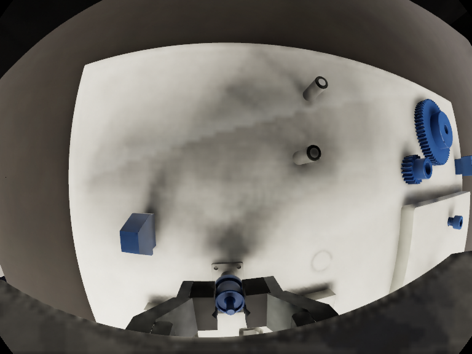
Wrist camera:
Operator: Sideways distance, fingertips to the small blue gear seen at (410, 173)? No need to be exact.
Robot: About 5 inches right, I think.
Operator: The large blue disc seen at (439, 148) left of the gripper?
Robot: No.
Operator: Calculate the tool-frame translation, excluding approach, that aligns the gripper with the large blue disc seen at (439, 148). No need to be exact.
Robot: Move 7 inches right and 3 inches up.
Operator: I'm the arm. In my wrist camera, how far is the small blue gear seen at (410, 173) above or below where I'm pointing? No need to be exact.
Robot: Offset is 2 inches up.
